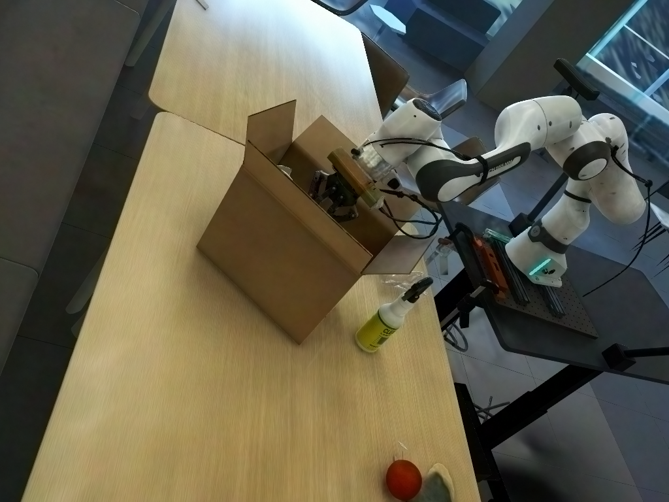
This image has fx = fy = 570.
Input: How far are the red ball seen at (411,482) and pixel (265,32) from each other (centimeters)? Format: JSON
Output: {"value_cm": 188}
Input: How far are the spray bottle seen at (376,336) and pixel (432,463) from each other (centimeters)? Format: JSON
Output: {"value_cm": 31}
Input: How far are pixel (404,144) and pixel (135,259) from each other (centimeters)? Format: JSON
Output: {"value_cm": 61}
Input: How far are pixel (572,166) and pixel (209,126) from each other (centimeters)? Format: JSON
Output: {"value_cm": 100}
